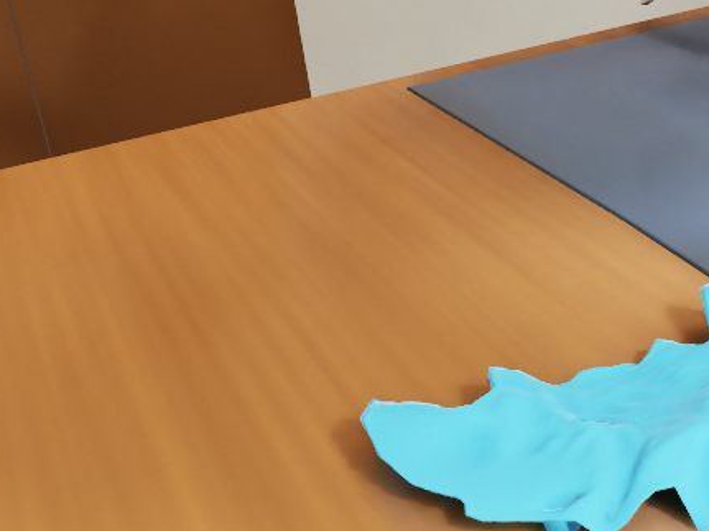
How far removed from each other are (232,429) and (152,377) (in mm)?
60

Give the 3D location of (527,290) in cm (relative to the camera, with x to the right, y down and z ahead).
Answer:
(6.8, 1.0, 51.2)

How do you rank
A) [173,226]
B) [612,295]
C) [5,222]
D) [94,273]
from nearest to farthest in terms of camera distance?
[612,295], [94,273], [173,226], [5,222]

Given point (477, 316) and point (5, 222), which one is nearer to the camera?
point (477, 316)

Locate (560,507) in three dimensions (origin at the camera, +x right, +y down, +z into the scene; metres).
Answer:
(0.058, 0.068, 0.365)

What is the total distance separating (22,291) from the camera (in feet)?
1.948

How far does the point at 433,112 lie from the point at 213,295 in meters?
0.242

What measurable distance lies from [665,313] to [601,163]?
6.53 inches

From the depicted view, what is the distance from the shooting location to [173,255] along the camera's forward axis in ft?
1.988

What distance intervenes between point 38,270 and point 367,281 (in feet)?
0.544

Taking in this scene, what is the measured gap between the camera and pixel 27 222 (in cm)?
68.0

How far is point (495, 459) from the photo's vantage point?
386 mm

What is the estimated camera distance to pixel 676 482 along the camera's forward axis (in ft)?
1.160

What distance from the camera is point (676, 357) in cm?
42.6

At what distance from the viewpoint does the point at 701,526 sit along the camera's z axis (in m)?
0.351

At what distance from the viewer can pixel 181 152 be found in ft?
2.470

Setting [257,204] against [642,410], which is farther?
[257,204]

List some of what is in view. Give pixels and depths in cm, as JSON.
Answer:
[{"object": "light blue cloth", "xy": [665, 406], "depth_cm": 39.7}]
